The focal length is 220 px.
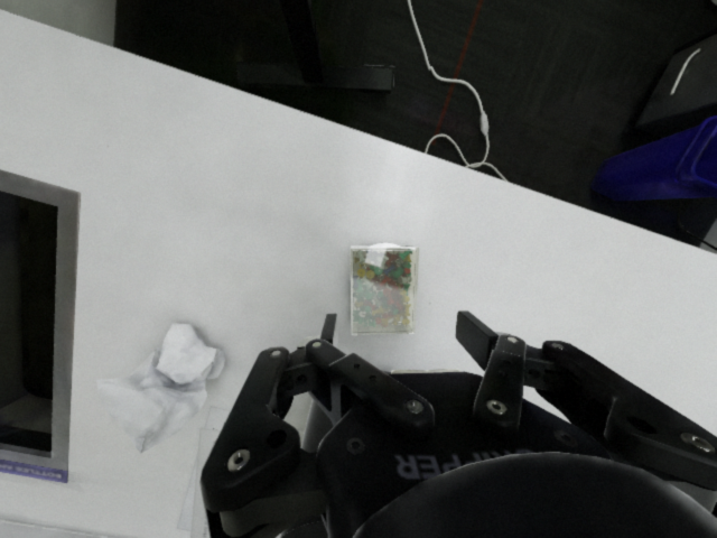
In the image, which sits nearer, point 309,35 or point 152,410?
point 152,410

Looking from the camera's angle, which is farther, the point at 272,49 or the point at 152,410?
the point at 272,49

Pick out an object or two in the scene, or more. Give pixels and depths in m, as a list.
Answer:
- crumpled white paper (163,408): 0.195 m
- blue recycling bin (676,167): 0.738 m

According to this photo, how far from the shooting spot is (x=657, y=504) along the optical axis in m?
0.030

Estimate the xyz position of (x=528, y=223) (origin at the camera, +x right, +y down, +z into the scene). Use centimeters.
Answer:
(18.2, -4.9, 23.8)

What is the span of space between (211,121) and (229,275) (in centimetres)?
14.8

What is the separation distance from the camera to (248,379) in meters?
0.086

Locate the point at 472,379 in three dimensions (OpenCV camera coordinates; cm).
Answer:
(4.6, 4.4, 8.9)

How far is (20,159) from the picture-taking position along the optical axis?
20.9 cm

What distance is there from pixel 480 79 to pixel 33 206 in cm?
142.7

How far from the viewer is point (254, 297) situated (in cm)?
24.5

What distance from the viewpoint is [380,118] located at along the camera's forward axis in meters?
0.984

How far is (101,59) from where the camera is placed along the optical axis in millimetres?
195

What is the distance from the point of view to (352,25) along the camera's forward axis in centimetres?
90.8

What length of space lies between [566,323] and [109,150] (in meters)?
0.519

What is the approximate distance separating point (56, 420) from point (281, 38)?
4.269 feet

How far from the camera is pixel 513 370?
0.276 feet

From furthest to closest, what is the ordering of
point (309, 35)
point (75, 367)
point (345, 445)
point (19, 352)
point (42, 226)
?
point (309, 35), point (19, 352), point (42, 226), point (75, 367), point (345, 445)
